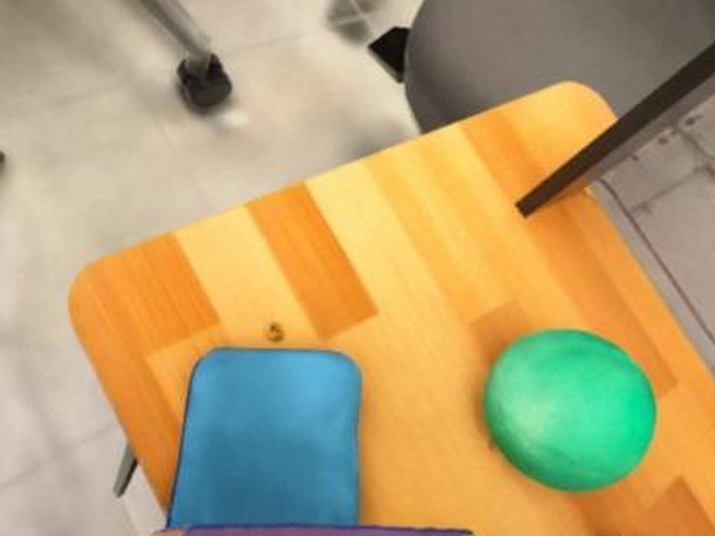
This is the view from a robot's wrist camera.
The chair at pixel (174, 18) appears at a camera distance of 0.843 m.
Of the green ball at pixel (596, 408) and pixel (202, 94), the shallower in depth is the green ball at pixel (596, 408).
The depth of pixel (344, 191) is 0.302 m.
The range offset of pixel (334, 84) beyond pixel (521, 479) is 0.769 m.
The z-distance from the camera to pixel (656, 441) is 0.310 m.
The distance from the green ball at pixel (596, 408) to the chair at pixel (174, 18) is 0.770 m.
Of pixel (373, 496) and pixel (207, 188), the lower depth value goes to pixel (373, 496).
